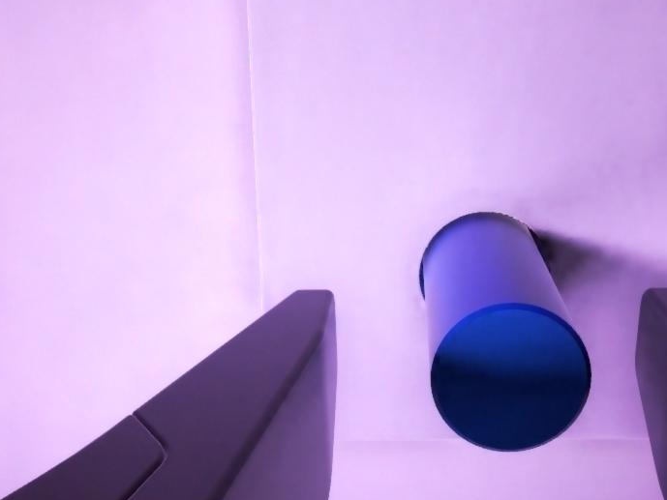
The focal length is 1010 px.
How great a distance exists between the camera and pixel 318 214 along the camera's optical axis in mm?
132

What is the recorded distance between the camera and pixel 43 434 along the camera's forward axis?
0.158 meters

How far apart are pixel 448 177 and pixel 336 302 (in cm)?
2.3

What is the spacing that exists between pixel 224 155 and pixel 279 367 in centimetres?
6.5

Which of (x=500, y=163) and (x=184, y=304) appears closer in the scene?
(x=500, y=163)

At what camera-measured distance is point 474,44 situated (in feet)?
0.409

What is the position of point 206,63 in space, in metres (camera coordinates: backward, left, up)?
(-0.141, 0.018, 0.026)

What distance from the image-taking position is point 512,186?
12.9 centimetres

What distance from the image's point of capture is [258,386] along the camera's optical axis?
0.081 m

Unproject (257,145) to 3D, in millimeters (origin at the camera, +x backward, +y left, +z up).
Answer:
(-130, 10, 13)

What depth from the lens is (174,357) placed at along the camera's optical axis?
153 millimetres

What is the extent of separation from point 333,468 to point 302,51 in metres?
0.066

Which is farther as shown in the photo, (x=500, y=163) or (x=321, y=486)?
(x=500, y=163)

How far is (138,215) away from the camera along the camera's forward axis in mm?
148

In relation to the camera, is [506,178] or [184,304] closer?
[506,178]

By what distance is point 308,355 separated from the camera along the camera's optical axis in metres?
0.088

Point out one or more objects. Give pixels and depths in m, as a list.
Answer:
- blue cylinder peg (499, 347): 0.097 m

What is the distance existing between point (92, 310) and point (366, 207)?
0.156 feet
